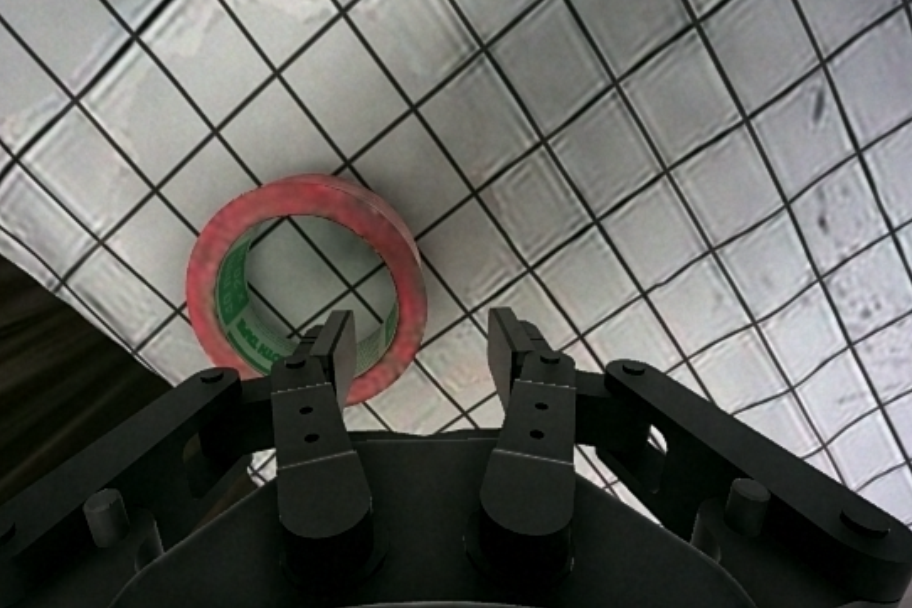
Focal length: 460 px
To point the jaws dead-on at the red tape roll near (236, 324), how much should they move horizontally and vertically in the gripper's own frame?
Left: 8.6cm, down: 1.7cm.

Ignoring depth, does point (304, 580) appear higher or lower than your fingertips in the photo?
Lower.

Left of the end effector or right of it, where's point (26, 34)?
Left.

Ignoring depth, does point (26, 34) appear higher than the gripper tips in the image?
Yes.

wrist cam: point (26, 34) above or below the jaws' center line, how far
Up: 10.6cm.

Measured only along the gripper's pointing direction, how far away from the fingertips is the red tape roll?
5.6cm.

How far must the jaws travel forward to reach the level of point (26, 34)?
8.4cm.

